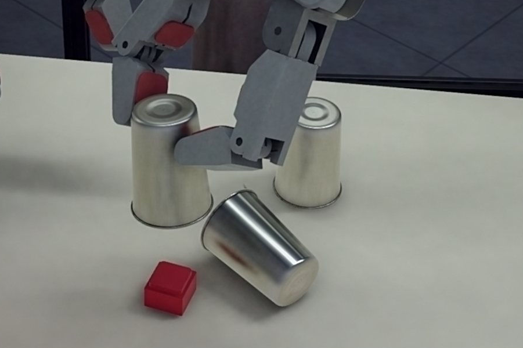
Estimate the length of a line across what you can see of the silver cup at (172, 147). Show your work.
True size ≈ 9.7 cm
Edges: (172, 93), (172, 229)
Apparent size = 229 - 93 = 136 px
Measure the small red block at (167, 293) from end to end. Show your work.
True size ≈ 3.7 cm
Edges: (163, 311), (176, 264)
Apparent size = sqrt((176 - 163)^2 + (311 - 264)^2) = 49 px
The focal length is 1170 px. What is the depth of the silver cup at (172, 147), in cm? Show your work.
Depth = focal length * true size / apparent size = 1170 * 9.7 / 136 = 83.4 cm
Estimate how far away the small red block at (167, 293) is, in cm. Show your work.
Depth = focal length * true size / apparent size = 1170 * 3.7 / 49 = 88.3 cm
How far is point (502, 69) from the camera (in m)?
2.570
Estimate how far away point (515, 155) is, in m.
1.081
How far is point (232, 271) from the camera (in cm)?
93.9
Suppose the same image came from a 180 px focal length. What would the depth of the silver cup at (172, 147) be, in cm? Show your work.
Depth = focal length * true size / apparent size = 180 * 9.7 / 136 = 12.8 cm
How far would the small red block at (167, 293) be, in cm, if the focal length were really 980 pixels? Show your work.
Depth = focal length * true size / apparent size = 980 * 3.7 / 49 = 74.0 cm
